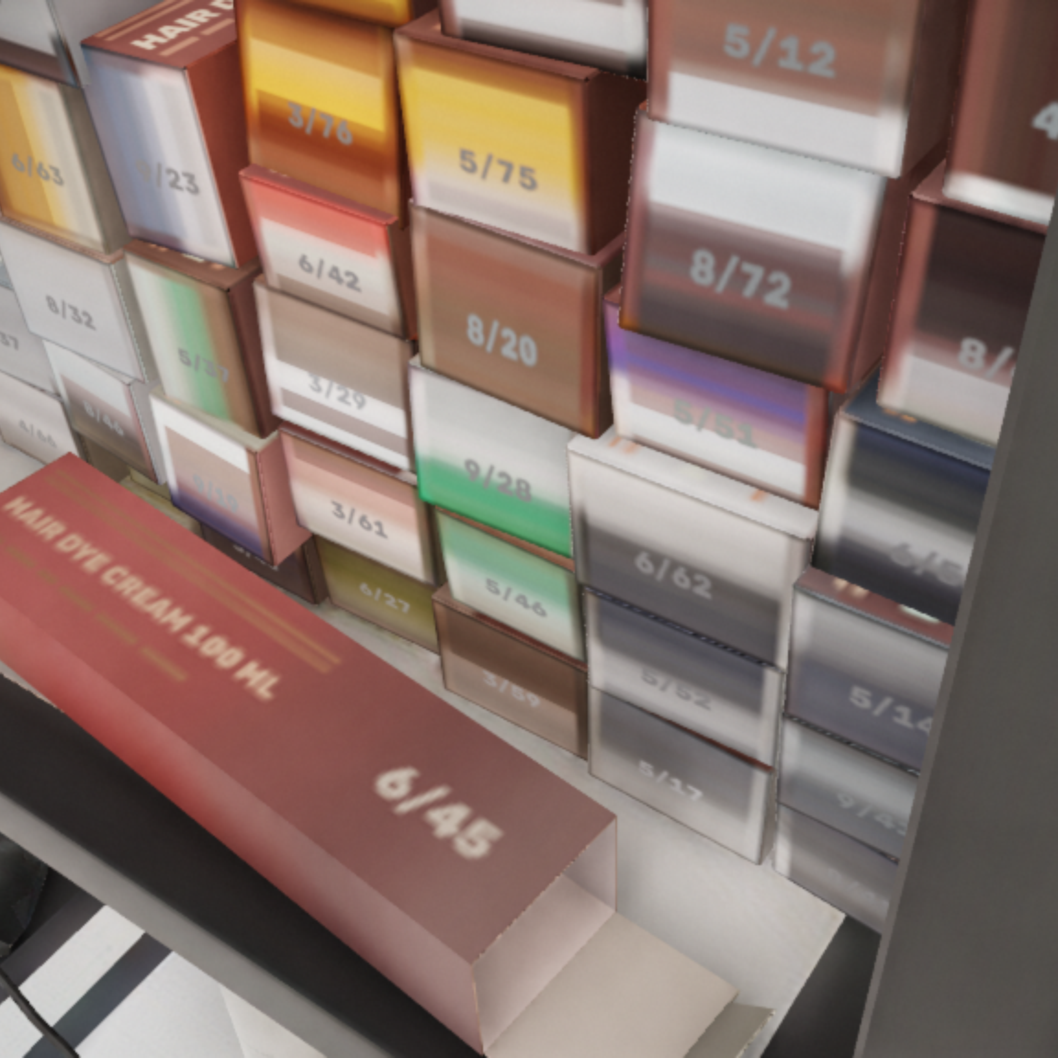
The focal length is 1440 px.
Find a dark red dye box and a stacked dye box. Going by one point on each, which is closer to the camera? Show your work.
Dark red dye box: at (438, 878), depth ≈ 28.0 cm
Stacked dye box: at (210, 485), depth ≈ 36.0 cm
Compare the depths: 28.0 < 36.0
Closer to the camera: dark red dye box
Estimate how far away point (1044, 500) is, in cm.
11.8
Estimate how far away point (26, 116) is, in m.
0.315
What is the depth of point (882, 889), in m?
0.295
